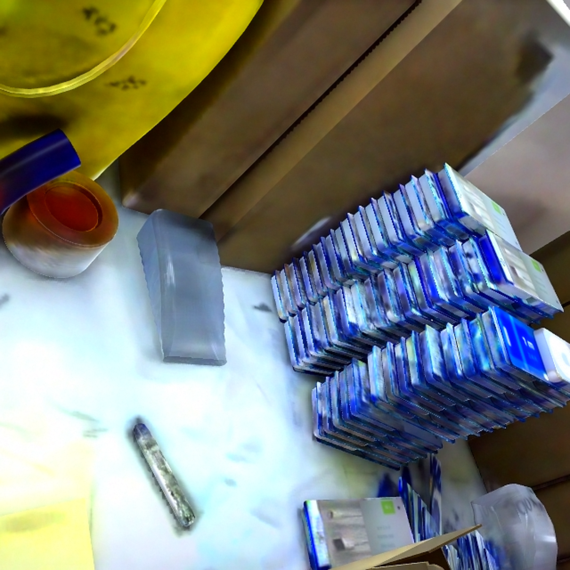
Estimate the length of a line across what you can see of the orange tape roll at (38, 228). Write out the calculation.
Real size: about 12.1 cm
Edge pixels: (10, 153), (89, 265)
Size in pixels = sqrt((89 - 10)^2 + (265 - 153)^2) = 137 px
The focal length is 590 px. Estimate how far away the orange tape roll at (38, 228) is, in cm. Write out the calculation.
Distance from the camera = focal length * real size / size in pixels = 590 * 12.1 / 137 = 52.1 cm
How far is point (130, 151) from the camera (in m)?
0.665
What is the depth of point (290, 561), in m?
0.564
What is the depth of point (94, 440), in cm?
49.4
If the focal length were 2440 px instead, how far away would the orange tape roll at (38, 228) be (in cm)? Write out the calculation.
Distance from the camera = focal length * real size / size in pixels = 2440 * 12.1 / 137 = 215.5 cm
